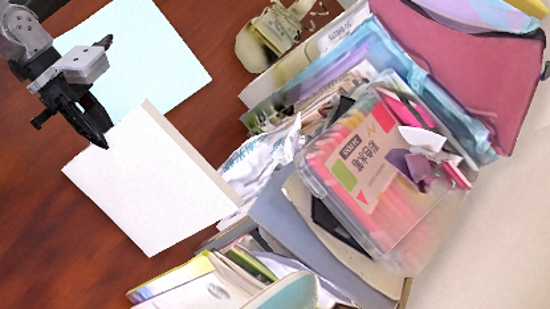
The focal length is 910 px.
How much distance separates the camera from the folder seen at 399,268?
roughly 105.8 cm
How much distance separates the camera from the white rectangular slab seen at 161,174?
roughly 111.0 cm
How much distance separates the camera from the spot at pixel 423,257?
roughly 107.6 cm
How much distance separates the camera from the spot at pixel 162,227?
roughly 118.4 cm
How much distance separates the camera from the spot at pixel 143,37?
roughly 136.1 cm
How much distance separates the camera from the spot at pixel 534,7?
roughly 107.9 cm
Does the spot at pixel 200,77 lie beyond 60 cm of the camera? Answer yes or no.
yes
